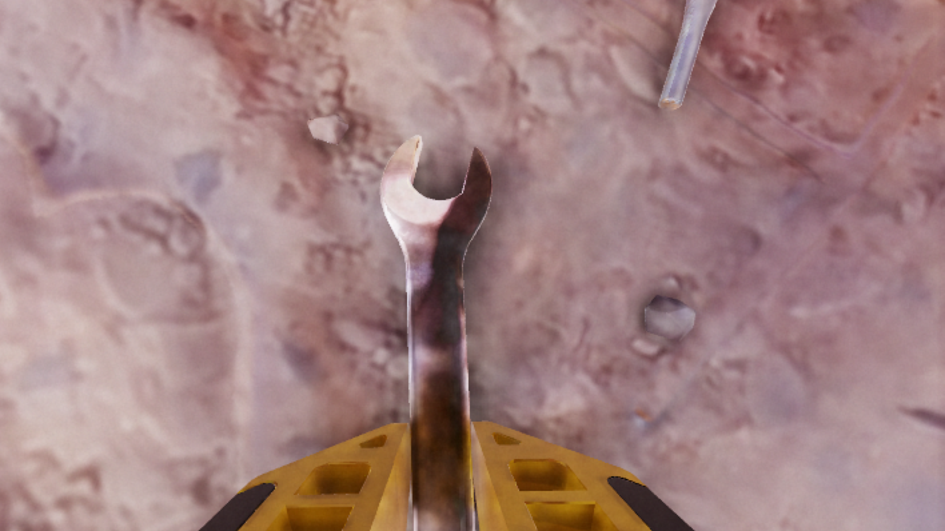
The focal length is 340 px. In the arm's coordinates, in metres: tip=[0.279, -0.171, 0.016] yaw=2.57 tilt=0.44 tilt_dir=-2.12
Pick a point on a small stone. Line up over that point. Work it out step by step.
Small stone: pixel (674, 314)
Where the gripper would land: (441, 425)
Error right in the picture ~ 0.065 m
Error up in the picture ~ 0.031 m
Picture right, in the arm's axes = (cos(yaw), sin(yaw)) = (cos(2.57), sin(2.57)) = (-0.841, 0.541)
Picture up, in the arm's axes = (-sin(yaw), cos(yaw)) = (-0.541, -0.841)
Move = error right * picture right + error up * picture up = 0.065 * (-0.841, 0.541) + 0.031 * (-0.541, -0.841) = (-0.071, 0.009) m
Goal = tip + move = (0.279, -0.171) + (-0.071, 0.009) = (0.208, -0.162) m
Length of the move = sqrt((-0.071)**2 + 0.009**2) = 0.072 m
Lined up before moving (within 0.02 m)? 0.072 >= 0.02, so no
